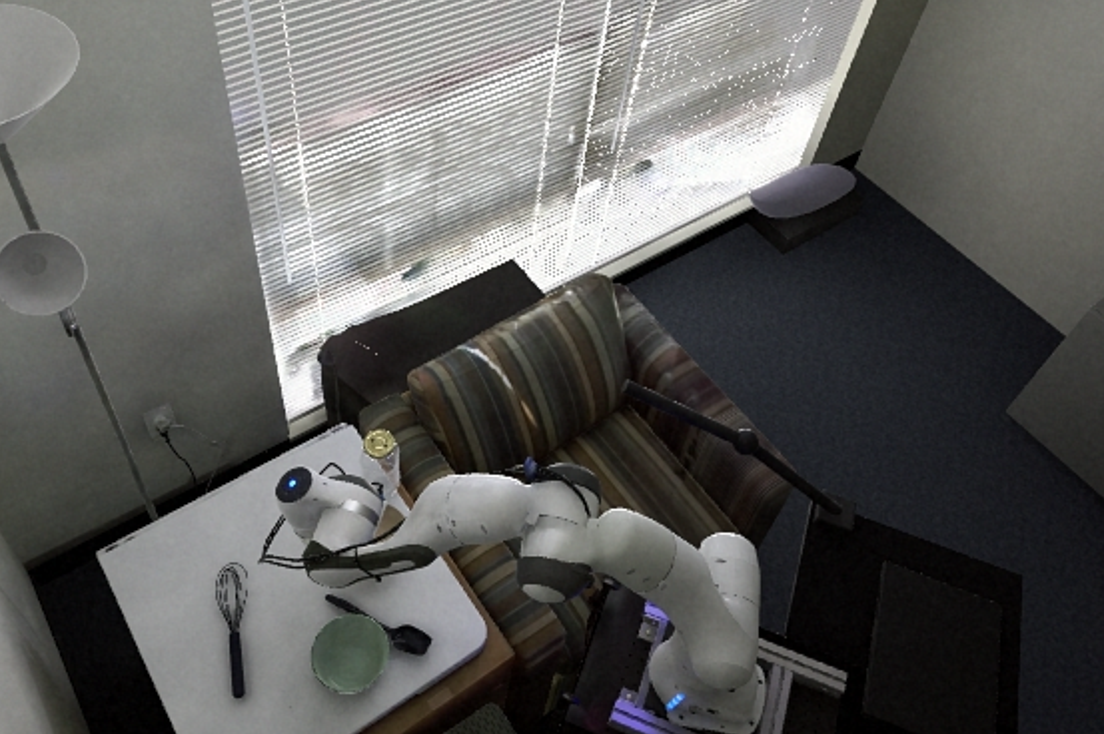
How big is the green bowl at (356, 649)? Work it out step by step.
Actual size: about 14.6 cm
Edges: (323, 627), (376, 679)
Apparent size = sqrt((376 - 323)^2 + (679 - 627)^2) = 74 px
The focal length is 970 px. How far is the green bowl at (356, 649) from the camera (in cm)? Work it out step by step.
Distance from the camera = focal length * actual size / apparent size = 970 * 14.6 / 74 = 191.4 cm
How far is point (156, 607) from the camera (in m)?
1.985
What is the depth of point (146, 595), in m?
2.000
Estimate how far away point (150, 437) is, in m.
2.530
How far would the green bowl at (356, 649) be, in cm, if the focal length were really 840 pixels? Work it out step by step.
Distance from the camera = focal length * actual size / apparent size = 840 * 14.6 / 74 = 165.7 cm
